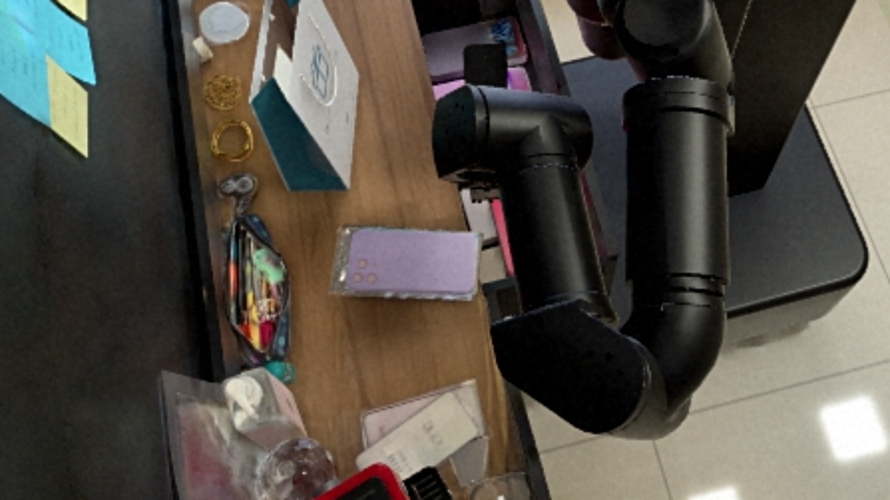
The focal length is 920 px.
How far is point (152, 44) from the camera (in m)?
1.24
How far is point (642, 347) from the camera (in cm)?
69.7
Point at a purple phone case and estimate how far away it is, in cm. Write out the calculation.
Location: (357, 271)
Opposite edges: (332, 260), (477, 266)
Span in pixels = sqrt((477 - 332)^2 + (266 - 260)^2) = 145 px
Real span ≈ 18.7 cm
Distance = focal length * real span / span in pixels = 920 * 18.7 / 145 = 118.6 cm
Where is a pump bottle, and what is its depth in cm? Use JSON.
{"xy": [257, 411], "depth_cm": 98.6}
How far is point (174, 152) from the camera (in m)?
1.22
